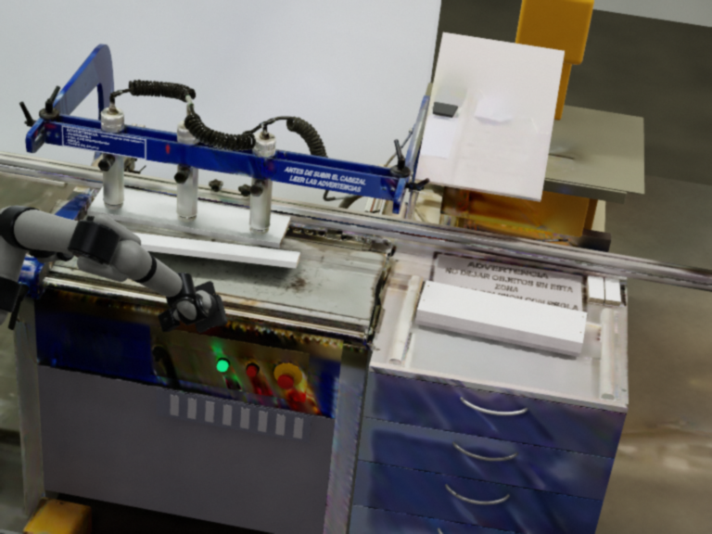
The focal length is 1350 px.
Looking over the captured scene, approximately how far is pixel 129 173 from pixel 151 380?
57.1 cm

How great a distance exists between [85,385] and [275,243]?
0.607 meters

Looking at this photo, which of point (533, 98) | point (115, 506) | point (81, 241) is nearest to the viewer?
point (81, 241)

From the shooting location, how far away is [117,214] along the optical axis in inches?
137.06

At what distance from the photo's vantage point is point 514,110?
3.456 m

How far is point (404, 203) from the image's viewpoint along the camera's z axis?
12.489ft

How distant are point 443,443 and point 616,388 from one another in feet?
1.399

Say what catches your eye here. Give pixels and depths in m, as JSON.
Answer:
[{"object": "off-white cylindrical rod", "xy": [403, 324], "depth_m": 3.245}, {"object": "metal guide rail", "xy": [559, 254], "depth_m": 3.471}, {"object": "silver clamp cylinder", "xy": [261, 188], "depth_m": 3.319}, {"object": "blue drawer cabinet", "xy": [514, 503], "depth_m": 3.299}]

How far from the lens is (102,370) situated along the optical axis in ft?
11.242

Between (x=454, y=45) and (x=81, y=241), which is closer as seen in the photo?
(x=81, y=241)

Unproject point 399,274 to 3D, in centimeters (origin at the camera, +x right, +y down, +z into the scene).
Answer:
(11.0, 2.0, 344.8)

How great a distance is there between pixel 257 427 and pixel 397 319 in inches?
18.60

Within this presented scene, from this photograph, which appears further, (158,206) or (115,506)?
(115,506)

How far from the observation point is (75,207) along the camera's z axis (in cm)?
345.6

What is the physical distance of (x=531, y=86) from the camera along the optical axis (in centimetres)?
347.6

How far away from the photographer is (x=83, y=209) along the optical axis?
3.469 metres

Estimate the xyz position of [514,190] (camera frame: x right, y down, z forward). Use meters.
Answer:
(0.398, -0.191, 3.387)

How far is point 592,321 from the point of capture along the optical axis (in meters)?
3.356
